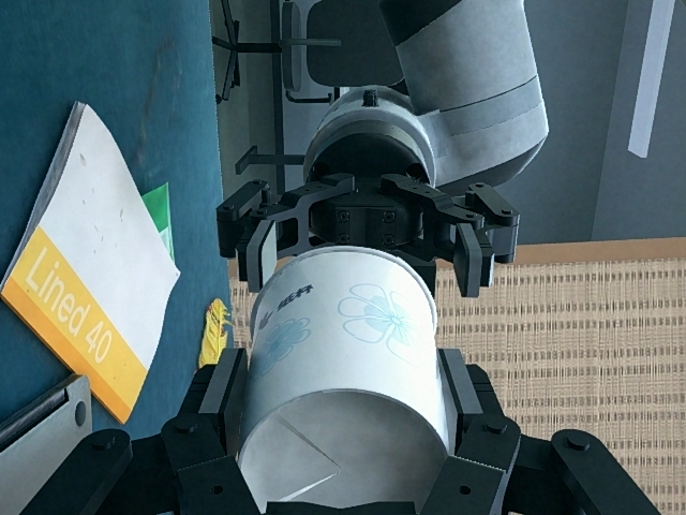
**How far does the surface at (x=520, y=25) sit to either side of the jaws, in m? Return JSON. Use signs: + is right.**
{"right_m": 0.125}

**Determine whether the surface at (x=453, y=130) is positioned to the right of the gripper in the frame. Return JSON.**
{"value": true}

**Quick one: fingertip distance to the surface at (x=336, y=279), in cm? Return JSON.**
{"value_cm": 3.1}

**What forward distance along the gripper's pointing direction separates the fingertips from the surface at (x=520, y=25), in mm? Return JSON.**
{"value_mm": 298}

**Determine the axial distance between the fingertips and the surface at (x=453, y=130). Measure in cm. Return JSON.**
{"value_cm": 28.8}

